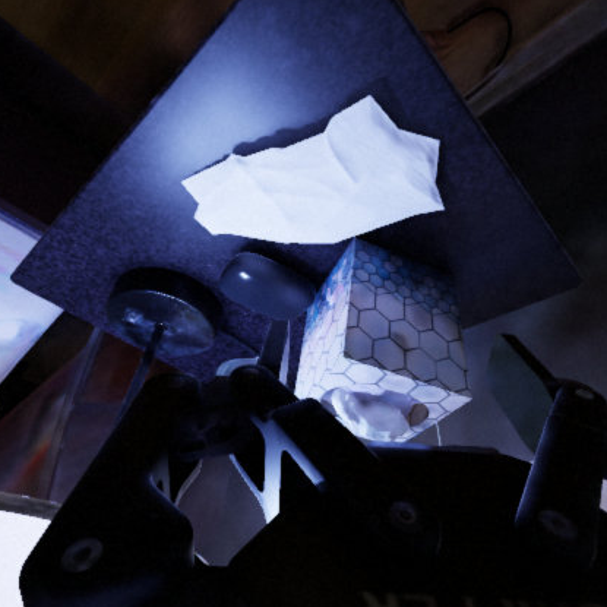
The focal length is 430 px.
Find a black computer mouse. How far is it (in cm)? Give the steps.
Pixel: (278, 293)
Edge pixels: (226, 267), (308, 308)
Size in pixels = √((308 − 226)² + (308 − 267)²) = 92 px
Real size ≈ 8.8 cm
Depth = focal length × real size / size in pixels = 430 × 8.8 / 92 = 41.1 cm
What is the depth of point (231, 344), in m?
0.538
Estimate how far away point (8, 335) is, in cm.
63.4
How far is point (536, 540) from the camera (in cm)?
6.9
